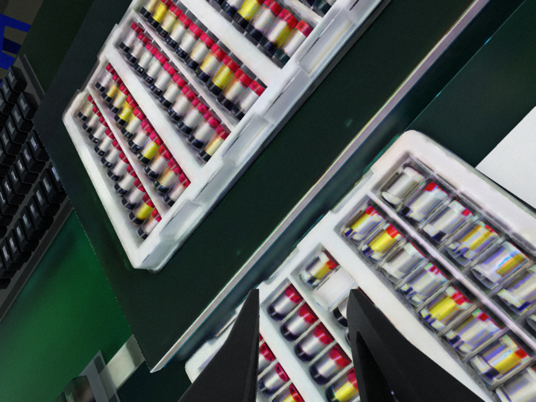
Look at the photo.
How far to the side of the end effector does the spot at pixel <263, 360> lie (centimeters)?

left: 1.8

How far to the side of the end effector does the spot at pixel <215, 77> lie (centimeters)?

left: 6.2

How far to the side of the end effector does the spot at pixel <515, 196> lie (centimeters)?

right: 17.5

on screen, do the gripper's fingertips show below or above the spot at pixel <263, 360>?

above

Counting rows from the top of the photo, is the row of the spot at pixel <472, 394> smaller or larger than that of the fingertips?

larger

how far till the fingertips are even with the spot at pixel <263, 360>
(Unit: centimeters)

10.2

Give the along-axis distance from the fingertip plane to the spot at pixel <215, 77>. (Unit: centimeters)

23.0

